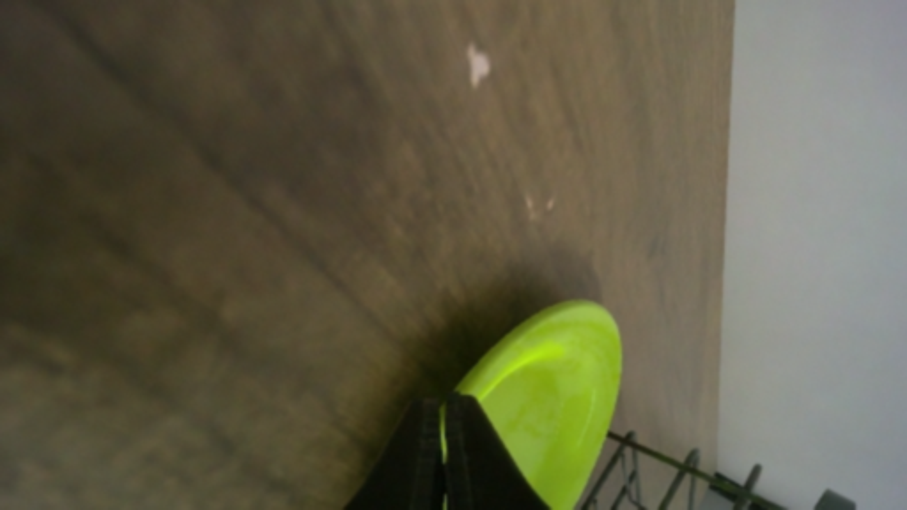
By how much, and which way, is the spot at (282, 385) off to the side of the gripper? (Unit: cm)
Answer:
3.8 centimeters left.
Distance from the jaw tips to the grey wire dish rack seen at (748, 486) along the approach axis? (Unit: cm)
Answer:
About 8.3 centimeters.
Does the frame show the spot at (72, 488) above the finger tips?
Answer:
No.
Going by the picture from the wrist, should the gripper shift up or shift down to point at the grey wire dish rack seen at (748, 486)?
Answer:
Down.
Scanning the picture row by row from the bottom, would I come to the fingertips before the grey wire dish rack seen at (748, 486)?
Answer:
No.
